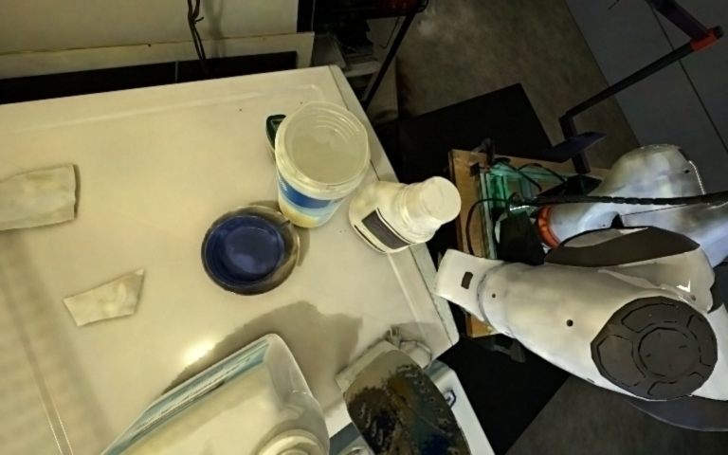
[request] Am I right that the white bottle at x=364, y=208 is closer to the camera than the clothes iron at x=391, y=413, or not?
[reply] No.
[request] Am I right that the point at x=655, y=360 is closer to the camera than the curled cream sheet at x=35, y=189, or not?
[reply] Yes.
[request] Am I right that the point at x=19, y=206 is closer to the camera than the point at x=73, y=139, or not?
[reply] Yes.
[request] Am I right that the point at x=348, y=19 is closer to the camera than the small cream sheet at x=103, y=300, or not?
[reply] No.
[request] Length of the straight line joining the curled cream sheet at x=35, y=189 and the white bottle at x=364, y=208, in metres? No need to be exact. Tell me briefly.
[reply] The distance is about 0.46 m.
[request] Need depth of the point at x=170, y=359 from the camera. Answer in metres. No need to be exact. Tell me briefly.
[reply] Close to 0.35 m.
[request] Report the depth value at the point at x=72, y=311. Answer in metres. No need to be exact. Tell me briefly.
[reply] Close to 0.32 m.
